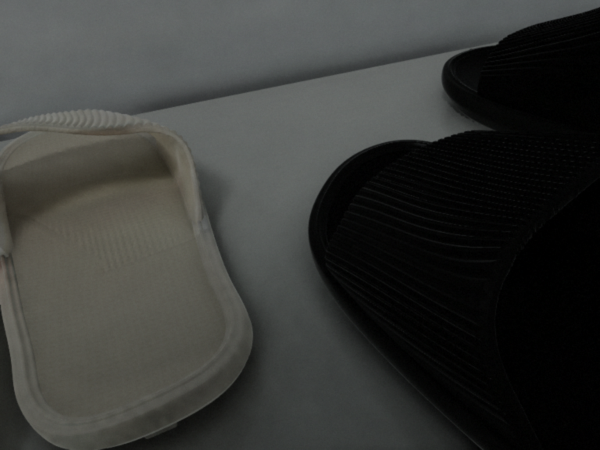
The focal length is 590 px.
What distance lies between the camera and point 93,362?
19.7 cm

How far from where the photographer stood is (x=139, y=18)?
1.311 feet

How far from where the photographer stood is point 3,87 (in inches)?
15.94

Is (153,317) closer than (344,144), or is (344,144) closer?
(153,317)

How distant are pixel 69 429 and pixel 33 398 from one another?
0.069 feet

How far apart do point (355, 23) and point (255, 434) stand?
0.332m

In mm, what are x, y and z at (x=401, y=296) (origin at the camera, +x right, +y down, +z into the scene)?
(30, 21, 173)

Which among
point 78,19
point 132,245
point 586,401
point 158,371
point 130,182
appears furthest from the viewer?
point 78,19

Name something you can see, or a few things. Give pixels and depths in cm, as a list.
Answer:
- white slipper [124,239]: 26.4 cm

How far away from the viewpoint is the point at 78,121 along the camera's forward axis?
0.889 feet

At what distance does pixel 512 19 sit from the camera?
1.486 feet

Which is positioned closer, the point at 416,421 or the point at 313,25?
the point at 416,421

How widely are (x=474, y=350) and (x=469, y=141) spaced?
0.309ft

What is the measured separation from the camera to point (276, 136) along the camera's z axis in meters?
0.355

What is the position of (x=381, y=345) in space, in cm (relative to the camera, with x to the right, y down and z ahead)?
(2.6, 3.8, 18.7)

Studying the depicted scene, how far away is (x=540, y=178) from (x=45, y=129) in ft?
0.645

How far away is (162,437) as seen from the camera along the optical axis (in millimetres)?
182

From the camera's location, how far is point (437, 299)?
0.513ft
